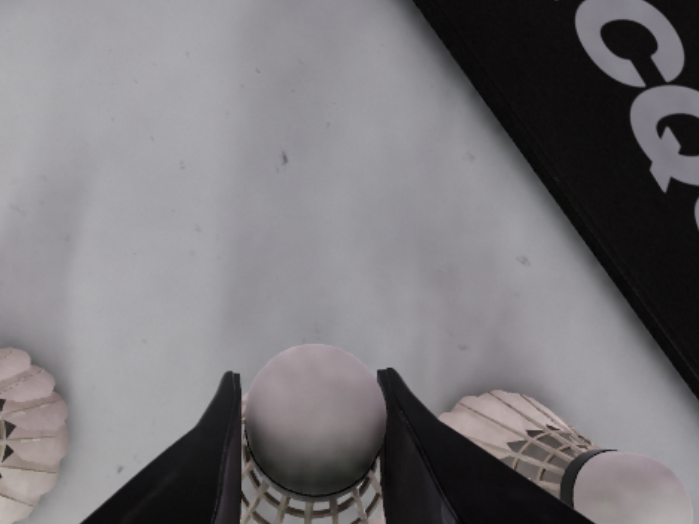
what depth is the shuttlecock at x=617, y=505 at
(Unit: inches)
Roughly 7.2 inches from the viewpoint.
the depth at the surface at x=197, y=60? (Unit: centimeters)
It's 26.9 centimeters away.
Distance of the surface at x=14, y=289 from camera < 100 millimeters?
no
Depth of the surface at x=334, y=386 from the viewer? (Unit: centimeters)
11.9 centimeters, roughly.
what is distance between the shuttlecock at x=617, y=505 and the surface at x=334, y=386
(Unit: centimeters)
I'd say 10.0 centimeters.
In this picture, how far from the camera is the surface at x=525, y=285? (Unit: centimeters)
Approximately 28.1 centimeters.
